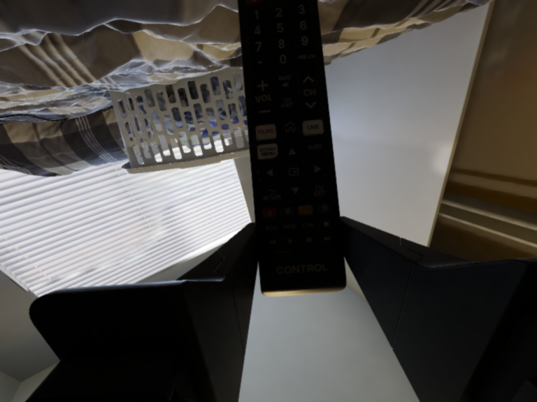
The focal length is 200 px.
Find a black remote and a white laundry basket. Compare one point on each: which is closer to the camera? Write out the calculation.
Black remote: at (304, 175), depth ≈ 9.9 cm
White laundry basket: at (215, 158), depth ≈ 60.1 cm
Compare the depths: 9.9 < 60.1
Closer to the camera: black remote
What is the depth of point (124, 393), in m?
0.032
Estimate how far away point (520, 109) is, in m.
1.073
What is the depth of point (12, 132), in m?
0.708
